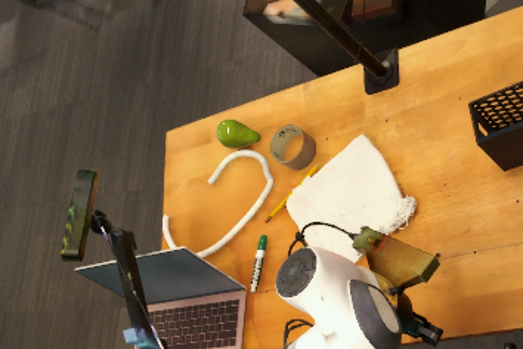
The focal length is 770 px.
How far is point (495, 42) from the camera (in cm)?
143.6
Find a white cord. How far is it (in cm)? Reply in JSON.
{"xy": [260, 201], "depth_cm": 164.1}
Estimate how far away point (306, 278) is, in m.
0.941
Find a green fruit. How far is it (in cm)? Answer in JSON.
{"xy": [237, 132], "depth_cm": 168.6}
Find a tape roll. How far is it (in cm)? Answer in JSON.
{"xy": [308, 150], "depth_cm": 158.3}
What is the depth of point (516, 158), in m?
1.313
